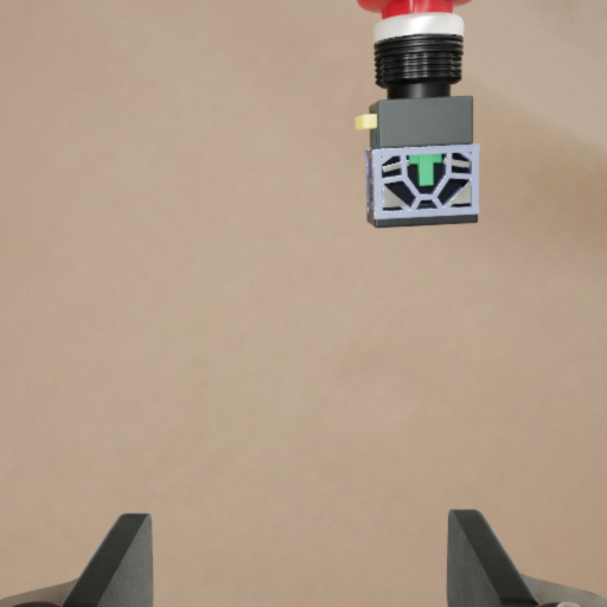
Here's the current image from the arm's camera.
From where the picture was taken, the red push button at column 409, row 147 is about 22.2 cm away.
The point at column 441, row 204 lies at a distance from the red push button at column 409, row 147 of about 2.2 cm.
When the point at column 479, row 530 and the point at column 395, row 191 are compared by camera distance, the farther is the point at column 395, row 191.
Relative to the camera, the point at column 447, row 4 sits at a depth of 21.6 cm.
